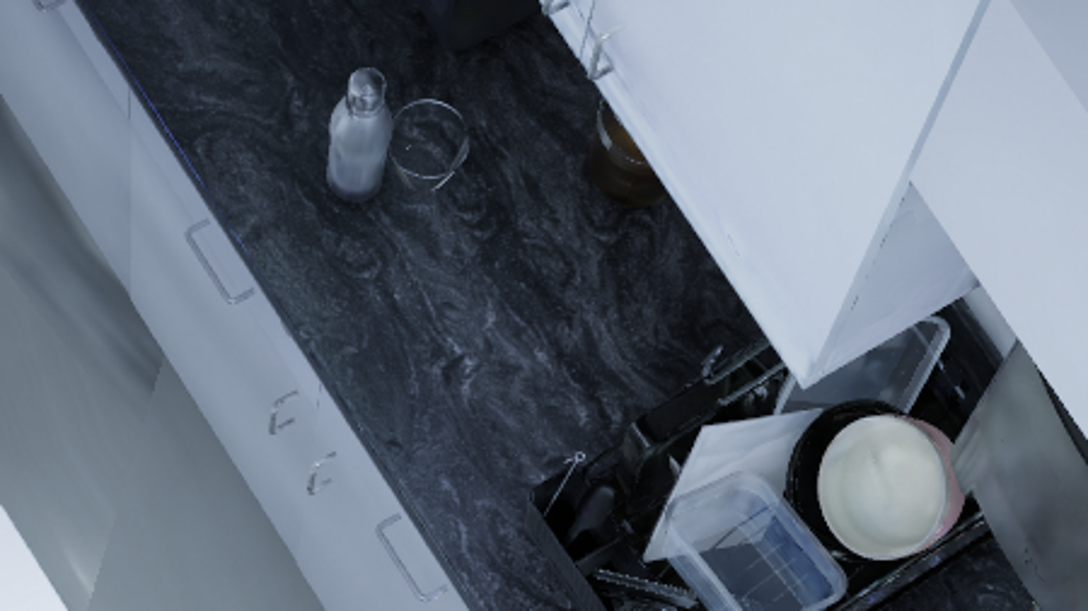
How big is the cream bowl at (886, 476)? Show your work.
True size: about 15.1 cm
Edges: (883, 415), (883, 559)
Size in the image = 559 - 415 = 144 px
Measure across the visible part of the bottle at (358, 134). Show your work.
True size: about 6.4 cm
Edges: (329, 128), (388, 140)
Size in the image = sqrt((388 - 329)^2 + (140 - 128)^2) = 60 px
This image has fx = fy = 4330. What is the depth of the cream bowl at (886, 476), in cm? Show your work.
Depth = focal length * true size / size in the image = 4330 * 15.1 / 144 = 454.0 cm
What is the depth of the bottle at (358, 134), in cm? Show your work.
Depth = focal length * true size / size in the image = 4330 * 6.4 / 60 = 461.9 cm
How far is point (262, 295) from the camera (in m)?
4.777
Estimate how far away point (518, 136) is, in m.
4.757
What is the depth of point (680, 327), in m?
4.720
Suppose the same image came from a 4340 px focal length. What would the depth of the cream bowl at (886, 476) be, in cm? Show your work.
Depth = focal length * true size / size in the image = 4340 * 15.1 / 144 = 455.1 cm
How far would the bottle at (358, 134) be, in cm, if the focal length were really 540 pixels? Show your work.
Depth = focal length * true size / size in the image = 540 * 6.4 / 60 = 57.6 cm
